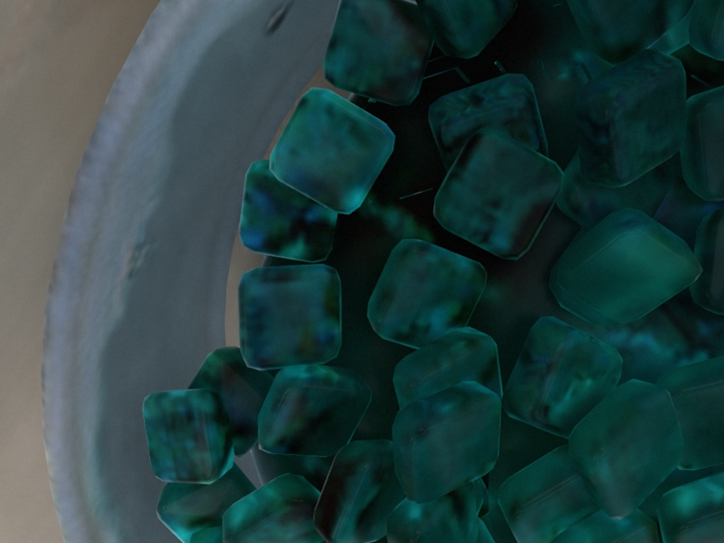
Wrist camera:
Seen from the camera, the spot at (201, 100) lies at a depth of 11.9 cm.
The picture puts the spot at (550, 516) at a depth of 9.8 cm.
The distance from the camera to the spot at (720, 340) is 10.9 cm.
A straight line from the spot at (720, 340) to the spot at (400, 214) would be 5.5 cm long.
